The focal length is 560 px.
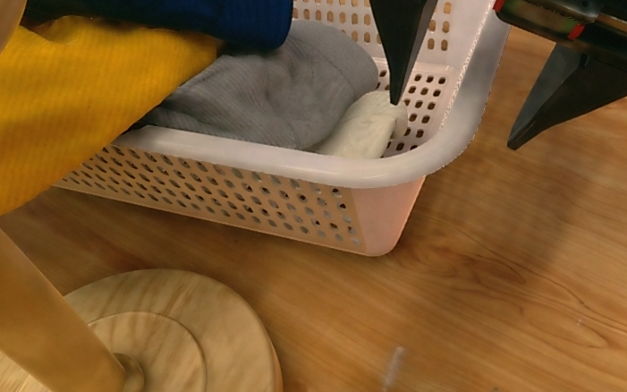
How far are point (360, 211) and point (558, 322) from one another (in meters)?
0.12

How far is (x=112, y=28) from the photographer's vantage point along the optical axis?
10.69 inches

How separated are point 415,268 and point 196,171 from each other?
5.23 inches

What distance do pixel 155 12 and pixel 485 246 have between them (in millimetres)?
212

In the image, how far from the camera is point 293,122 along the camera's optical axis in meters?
0.32

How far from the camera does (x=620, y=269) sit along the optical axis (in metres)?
0.29

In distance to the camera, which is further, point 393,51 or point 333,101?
point 333,101

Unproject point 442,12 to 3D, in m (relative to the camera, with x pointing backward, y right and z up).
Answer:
(-0.416, 0.096, 0.136)

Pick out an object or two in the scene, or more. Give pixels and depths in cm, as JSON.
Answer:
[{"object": "white plastic basket", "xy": [368, 210], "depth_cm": 26.8}]

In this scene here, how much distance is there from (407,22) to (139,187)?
203 mm

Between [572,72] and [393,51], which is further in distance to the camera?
[393,51]

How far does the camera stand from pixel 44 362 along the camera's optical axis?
21.5 centimetres

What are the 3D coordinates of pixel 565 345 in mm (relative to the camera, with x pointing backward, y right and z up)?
(-269, 127, -75)

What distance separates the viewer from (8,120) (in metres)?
0.23

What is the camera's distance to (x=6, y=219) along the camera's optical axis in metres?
0.40

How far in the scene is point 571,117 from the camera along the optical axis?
0.22 meters

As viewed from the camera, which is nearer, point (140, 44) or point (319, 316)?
point (140, 44)

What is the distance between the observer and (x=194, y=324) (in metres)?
0.29
